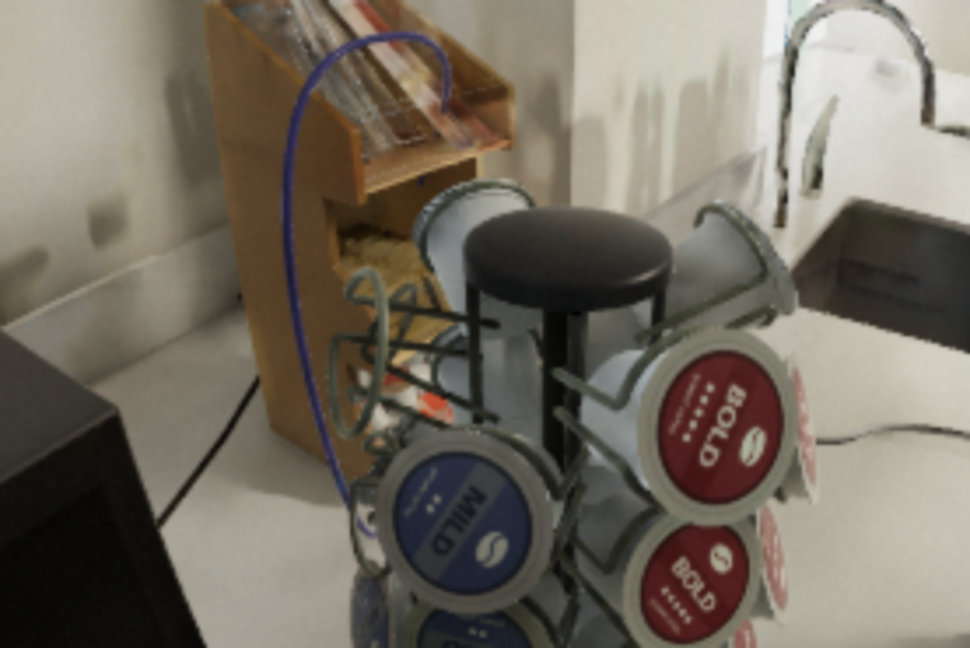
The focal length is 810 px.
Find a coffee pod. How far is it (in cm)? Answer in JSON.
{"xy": [492, 541], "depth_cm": 20.4}
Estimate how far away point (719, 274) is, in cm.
27.0
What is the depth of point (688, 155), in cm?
103.2
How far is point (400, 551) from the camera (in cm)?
21.0
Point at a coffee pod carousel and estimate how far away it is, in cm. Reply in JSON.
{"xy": [604, 271], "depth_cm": 22.6}
